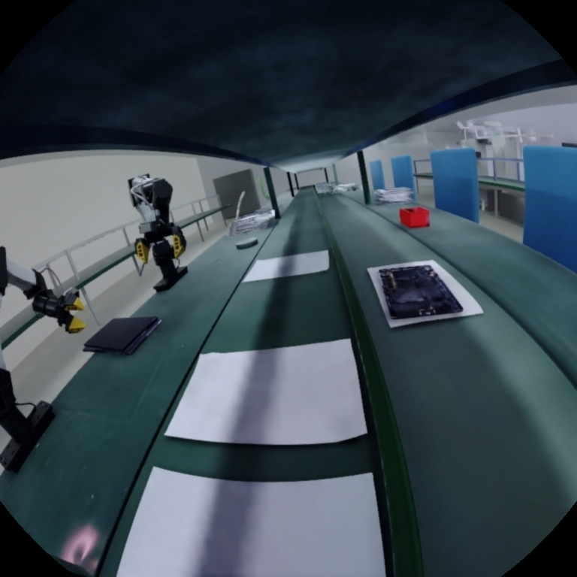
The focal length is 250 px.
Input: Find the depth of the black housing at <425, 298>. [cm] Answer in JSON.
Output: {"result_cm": 47.4}
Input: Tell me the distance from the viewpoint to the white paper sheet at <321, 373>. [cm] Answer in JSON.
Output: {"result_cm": 36.3}
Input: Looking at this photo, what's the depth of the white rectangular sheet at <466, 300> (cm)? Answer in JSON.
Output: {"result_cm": 43.1}
